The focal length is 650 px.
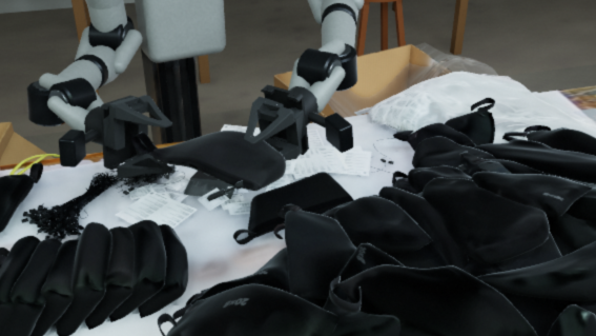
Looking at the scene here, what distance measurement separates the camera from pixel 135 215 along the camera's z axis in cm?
109.0

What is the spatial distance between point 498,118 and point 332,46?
18.43 inches

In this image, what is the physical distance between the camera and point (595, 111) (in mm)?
1460

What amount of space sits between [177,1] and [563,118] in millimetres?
829

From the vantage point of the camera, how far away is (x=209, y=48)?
1380 mm

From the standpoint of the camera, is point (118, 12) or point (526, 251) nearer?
point (526, 251)

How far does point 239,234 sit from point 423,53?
1339 mm

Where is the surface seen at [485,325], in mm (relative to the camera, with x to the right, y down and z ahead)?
(206, 174, 720)

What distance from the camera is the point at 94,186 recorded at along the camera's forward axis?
3.833 ft

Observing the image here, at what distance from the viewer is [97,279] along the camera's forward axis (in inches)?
33.69

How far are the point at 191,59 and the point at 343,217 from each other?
2.341 ft

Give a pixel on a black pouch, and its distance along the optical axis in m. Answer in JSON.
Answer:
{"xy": [237, 160], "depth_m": 0.859}

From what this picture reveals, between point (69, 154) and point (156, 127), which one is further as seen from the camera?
point (156, 127)

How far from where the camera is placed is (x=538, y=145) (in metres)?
1.125

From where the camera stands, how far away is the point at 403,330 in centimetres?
70.6

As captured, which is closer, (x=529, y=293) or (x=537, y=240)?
(x=529, y=293)

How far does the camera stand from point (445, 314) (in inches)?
28.95

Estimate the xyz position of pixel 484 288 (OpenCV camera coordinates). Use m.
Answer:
(0.216, 0.139, 0.758)
